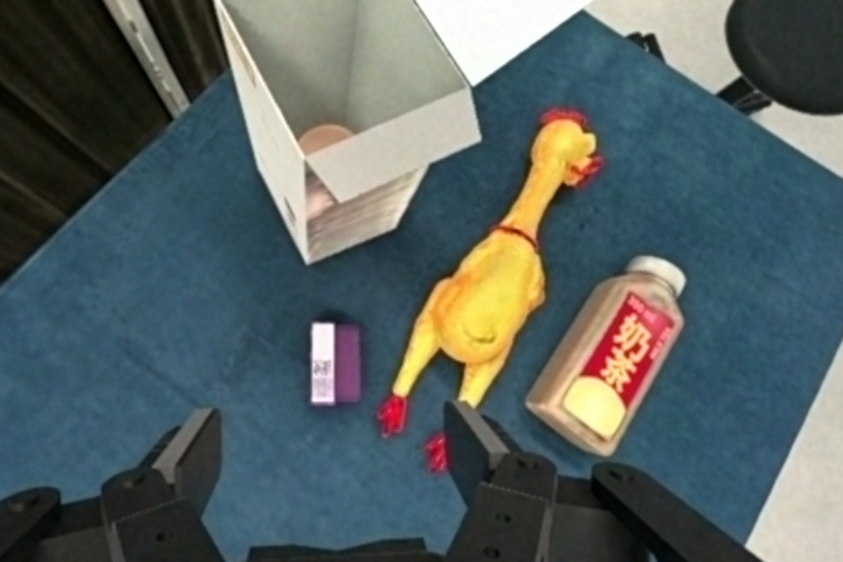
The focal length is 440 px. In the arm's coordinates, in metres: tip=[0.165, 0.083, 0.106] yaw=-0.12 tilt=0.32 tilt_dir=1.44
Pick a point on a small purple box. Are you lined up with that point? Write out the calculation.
Small purple box: at (341, 346)
Going straight down, the gripper lands at: (331, 399)
Offset right in the picture ≈ 0.007 m
Offset up in the picture ≈ 0.039 m
Picture right, in the arm's axes = (cos(yaw), sin(yaw)) = (cos(-0.12), sin(-0.12)) = (0.993, -0.120)
Picture up, in the arm's axes = (-sin(yaw), cos(yaw)) = (0.120, 0.993)
Move = offset right · picture right + offset up · picture up = 0.007 · (0.993, -0.120) + 0.039 · (0.120, 0.993) = (0.012, 0.038) m
Target = tip + move = (0.165, 0.083) + (0.012, 0.038) = (0.177, 0.121) m
Length of the move = √(0.012² + 0.038²) = 0.040 m
Lined up (within 0.02 m)? 0.040 ≥ 0.02, so no
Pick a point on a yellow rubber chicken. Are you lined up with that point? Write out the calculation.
Yellow rubber chicken: at (480, 336)
Going straight down, the gripper lands at: (331, 399)
Offset right in the picture ≈ 0.108 m
Offset up in the picture ≈ 0.041 m
Picture right, in the arm's axes = (cos(yaw), sin(yaw)) = (cos(-0.12), sin(-0.12)) = (0.993, -0.120)
Picture up, in the arm's axes = (-sin(yaw), cos(yaw)) = (0.120, 0.993)
Move = offset right · picture right + offset up · picture up = 0.108 · (0.993, -0.120) + 0.041 · (0.120, 0.993) = (0.112, 0.028) m
Target = tip + move = (0.165, 0.083) + (0.112, 0.028) = (0.277, 0.111) m
Length of the move = √(0.112² + 0.028²) = 0.115 m
Lined up (within 0.02 m)? 0.115 ≥ 0.02, so no
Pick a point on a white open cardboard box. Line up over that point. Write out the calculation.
White open cardboard box: at (293, 47)
Going straight down, the gripper lands at: (331, 399)
Offset right in the picture ≈ -0.022 m
Offset up in the picture ≈ 0.217 m
Picture right, in the arm's axes = (cos(yaw), sin(yaw)) = (cos(-0.12), sin(-0.12)) = (0.993, -0.120)
Picture up, in the arm's axes = (-sin(yaw), cos(yaw)) = (0.120, 0.993)
Move = offset right · picture right + offset up · picture up = -0.022 · (0.993, -0.120) + 0.217 · (0.120, 0.993) = (0.004, 0.218) m
Target = tip + move = (0.165, 0.083) + (0.004, 0.218) = (0.169, 0.301) m
Length of the move = √(0.004² + 0.218²) = 0.218 m
Already lined up (within 0.02 m)? 0.218 ≥ 0.02, so no
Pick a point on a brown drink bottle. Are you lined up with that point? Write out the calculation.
Brown drink bottle: at (574, 389)
Going straight down, the gripper lands at: (331, 399)
Offset right in the picture ≈ 0.180 m
Offset up in the picture ≈ 0.002 m
Picture right, in the arm's axes = (cos(yaw), sin(yaw)) = (cos(-0.12), sin(-0.12)) = (0.993, -0.120)
Picture up, in the arm's axes = (-sin(yaw), cos(yaw)) = (0.120, 0.993)
Move = offset right · picture right + offset up · picture up = 0.180 · (0.993, -0.120) + 0.002 · (0.120, 0.993) = (0.179, -0.020) m
Target = tip + move = (0.165, 0.083) + (0.179, -0.020) = (0.344, 0.063) m
Length of the move = √(0.179² + (-0.020)²) = 0.180 m
Lined up (within 0.02 m)? 0.180 ≥ 0.02, so no
